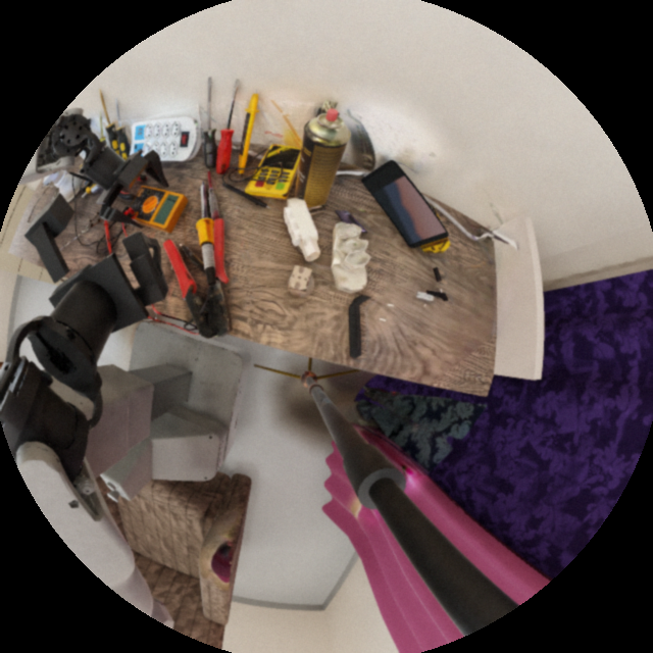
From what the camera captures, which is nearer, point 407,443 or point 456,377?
point 456,377

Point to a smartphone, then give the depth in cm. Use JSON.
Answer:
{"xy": [400, 209], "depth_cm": 36.3}

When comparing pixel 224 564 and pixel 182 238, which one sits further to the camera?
pixel 224 564

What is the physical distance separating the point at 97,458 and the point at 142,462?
12.01 inches

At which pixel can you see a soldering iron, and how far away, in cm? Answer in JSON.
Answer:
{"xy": [206, 234], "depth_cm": 30.5}

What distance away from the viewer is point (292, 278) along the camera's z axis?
309mm

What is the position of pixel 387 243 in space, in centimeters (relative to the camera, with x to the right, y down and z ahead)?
(10.5, -14.4, 38.0)

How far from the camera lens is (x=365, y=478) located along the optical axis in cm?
10.2

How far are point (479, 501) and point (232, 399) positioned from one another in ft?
2.80

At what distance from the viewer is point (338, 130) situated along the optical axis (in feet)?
0.66

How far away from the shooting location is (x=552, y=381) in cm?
37.5

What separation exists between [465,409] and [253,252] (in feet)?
2.50

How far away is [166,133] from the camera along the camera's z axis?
266mm

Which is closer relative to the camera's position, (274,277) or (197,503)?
(274,277)

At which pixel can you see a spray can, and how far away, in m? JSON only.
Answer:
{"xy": [315, 170], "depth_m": 0.262}

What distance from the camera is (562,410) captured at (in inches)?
12.18

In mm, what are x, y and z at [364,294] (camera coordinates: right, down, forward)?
(61, -51, 368)

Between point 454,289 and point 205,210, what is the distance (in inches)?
18.36

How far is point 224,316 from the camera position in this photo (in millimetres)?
313

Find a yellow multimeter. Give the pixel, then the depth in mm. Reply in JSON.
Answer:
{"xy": [161, 212], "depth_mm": 303}

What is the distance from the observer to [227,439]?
2.532 ft
